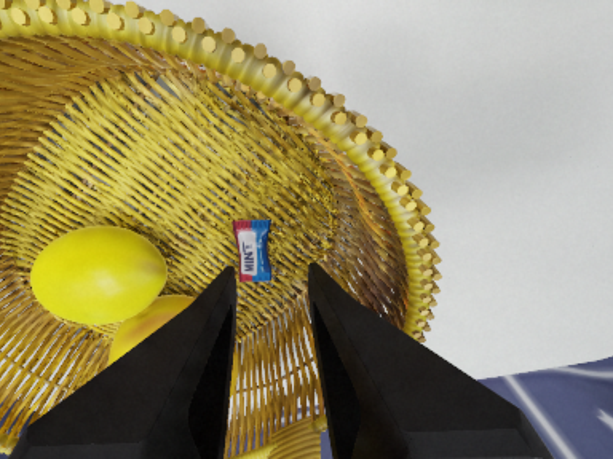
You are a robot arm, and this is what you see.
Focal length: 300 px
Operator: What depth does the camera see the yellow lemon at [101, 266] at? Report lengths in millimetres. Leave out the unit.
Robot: 134
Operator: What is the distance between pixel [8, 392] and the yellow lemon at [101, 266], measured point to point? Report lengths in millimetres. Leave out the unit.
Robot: 136
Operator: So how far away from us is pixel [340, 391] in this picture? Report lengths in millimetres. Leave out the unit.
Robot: 92
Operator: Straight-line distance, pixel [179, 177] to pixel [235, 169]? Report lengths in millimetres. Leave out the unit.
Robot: 32
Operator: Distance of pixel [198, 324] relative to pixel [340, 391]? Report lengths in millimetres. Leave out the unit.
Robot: 51
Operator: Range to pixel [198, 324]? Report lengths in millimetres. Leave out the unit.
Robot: 67
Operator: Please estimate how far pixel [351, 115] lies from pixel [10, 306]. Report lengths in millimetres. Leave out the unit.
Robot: 253
